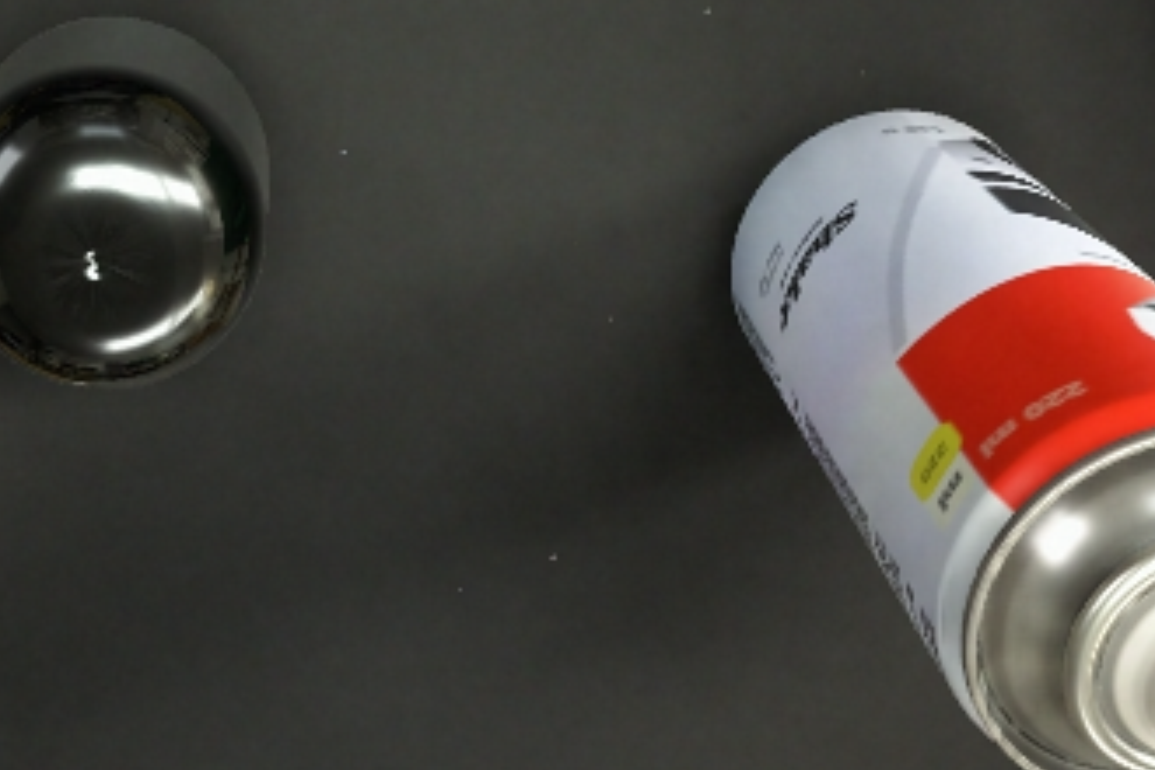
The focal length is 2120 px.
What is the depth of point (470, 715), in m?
0.417
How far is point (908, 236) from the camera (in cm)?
30.8
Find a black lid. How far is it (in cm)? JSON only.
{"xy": [89, 145], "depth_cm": 31.5}
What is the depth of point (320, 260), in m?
0.374
